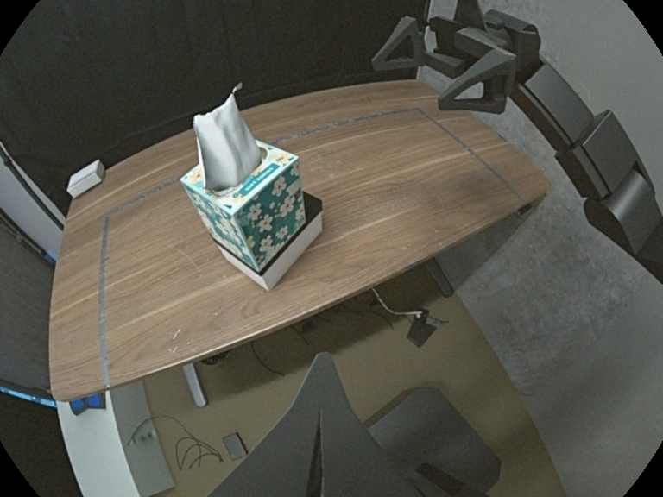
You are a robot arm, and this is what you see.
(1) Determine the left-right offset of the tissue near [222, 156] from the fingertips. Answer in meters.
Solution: 0.111 meters to the left
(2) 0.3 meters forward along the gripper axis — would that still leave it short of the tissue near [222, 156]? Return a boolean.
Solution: false
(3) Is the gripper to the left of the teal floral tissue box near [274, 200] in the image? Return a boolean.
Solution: false
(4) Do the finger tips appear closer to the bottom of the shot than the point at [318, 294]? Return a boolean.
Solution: true
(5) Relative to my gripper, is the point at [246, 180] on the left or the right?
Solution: left
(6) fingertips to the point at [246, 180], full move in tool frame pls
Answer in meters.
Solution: 0.095 meters to the left, then 0.027 meters up, then 0.225 meters forward
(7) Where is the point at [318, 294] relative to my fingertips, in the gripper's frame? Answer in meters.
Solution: 0.020 meters to the left, then 0.180 meters down, then 0.299 meters forward
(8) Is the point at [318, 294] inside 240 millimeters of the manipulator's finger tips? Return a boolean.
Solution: false
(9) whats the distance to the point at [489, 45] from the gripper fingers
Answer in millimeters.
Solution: 276 millimeters
